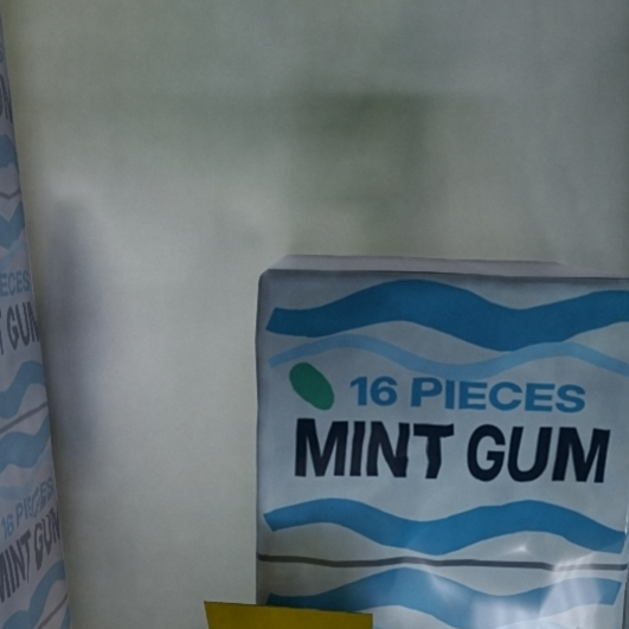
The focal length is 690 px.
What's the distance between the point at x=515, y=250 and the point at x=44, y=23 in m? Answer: 0.131 m.
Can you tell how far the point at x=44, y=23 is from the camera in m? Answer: 0.176 m.
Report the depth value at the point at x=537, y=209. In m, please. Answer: 0.178 m.
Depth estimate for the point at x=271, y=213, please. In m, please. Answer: 0.181 m.
